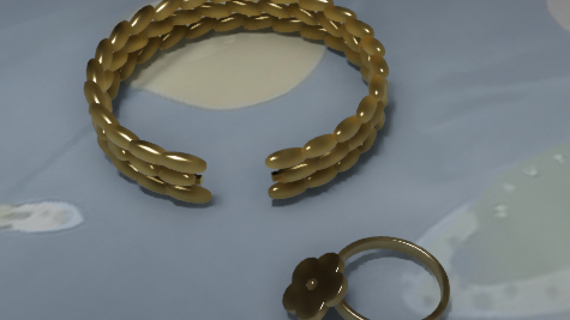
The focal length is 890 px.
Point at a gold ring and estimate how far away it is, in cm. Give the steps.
Location: (322, 276)
Edge pixels: (294, 270), (449, 298)
Size in the image = √((449 - 294)² + (298 - 270)²) = 158 px
True size ≈ 2.5 cm
Distance = focal length · true size / size in the image = 890 · 2.5 / 158 = 14.1 cm
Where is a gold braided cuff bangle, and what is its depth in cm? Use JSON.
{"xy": [299, 161], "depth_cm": 15.0}
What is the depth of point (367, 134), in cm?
16.0
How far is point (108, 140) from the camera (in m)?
0.156
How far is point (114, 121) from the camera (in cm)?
15.4
